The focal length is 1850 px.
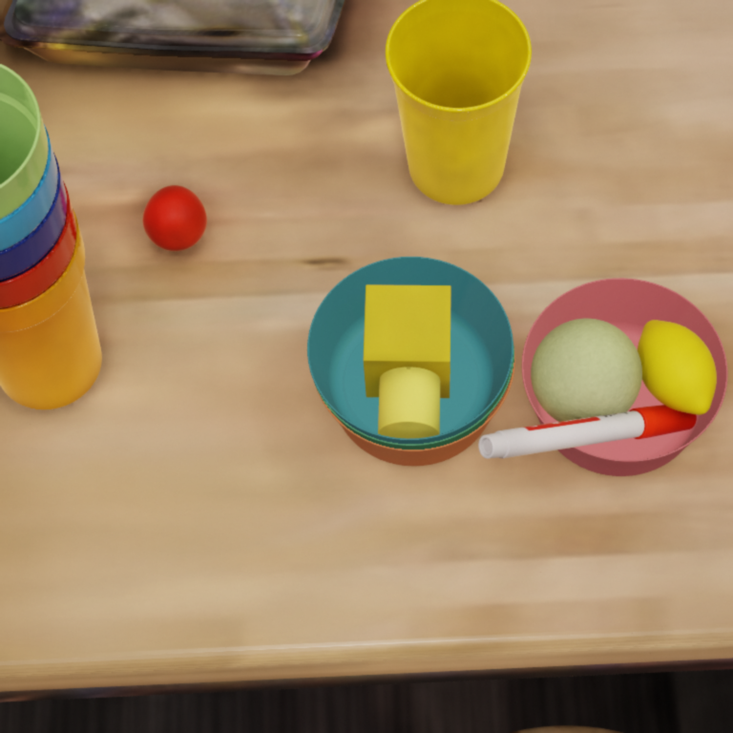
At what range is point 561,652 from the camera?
1067 millimetres

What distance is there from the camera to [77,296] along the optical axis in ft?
3.425

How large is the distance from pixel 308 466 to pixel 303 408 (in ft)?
0.125

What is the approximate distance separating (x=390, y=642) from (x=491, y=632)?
58 millimetres

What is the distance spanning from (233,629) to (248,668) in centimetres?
2.5

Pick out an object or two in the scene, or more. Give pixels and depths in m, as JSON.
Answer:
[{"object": "lemon", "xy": [688, 367], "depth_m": 1.070}, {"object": "yellow cup", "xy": [468, 111], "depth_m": 1.071}, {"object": "pale green ball", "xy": [588, 366], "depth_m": 1.059}, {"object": "orange bowl", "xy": [444, 452], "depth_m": 1.082}, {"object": "container", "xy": [136, 59], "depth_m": 1.228}, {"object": "yellow cube", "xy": [401, 339], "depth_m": 1.069}]

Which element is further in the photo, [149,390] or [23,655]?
[149,390]

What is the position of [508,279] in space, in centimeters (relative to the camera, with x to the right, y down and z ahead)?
(8.9, -5.5, 116.5)

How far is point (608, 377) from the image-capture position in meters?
1.060

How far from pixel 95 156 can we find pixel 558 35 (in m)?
0.320

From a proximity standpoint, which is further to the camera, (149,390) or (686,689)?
(686,689)

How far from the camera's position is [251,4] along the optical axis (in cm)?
120.6

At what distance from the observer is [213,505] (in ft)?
3.621

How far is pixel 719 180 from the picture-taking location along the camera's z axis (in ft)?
3.909

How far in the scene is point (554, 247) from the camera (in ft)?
3.851

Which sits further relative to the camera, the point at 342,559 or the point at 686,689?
the point at 686,689

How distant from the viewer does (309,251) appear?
3.867 ft

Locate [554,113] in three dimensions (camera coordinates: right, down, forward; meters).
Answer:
(0.123, -0.167, 1.219)
